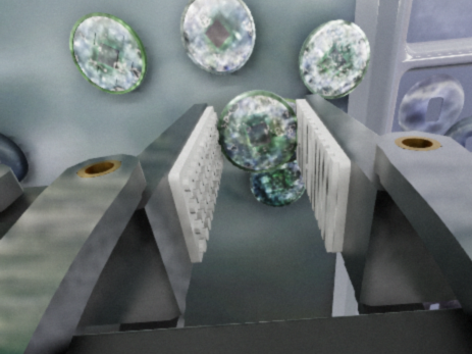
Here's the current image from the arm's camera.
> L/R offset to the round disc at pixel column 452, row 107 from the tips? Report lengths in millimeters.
85 mm right, roughly.
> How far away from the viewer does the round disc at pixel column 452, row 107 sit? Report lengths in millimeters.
It's roughly 124 mm from the lens.
